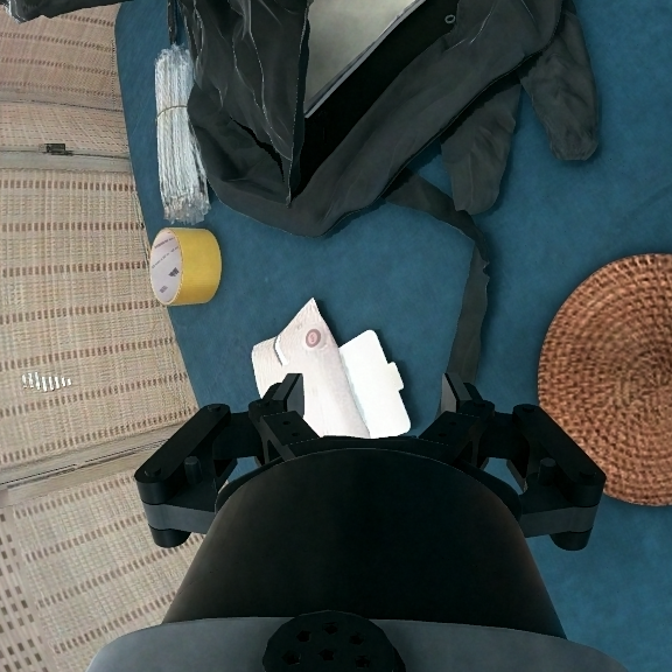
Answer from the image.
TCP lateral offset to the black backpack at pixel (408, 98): Right 2.4 cm
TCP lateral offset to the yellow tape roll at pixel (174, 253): Left 24.3 cm
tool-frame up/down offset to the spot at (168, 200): Up 11.7 cm
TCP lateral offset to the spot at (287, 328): Left 7.7 cm
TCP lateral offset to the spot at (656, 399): Right 16.5 cm
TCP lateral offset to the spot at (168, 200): Left 22.3 cm
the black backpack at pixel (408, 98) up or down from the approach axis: Up
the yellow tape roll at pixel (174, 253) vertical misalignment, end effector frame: Up 5.6 cm
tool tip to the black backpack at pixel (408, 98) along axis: 11.8 cm
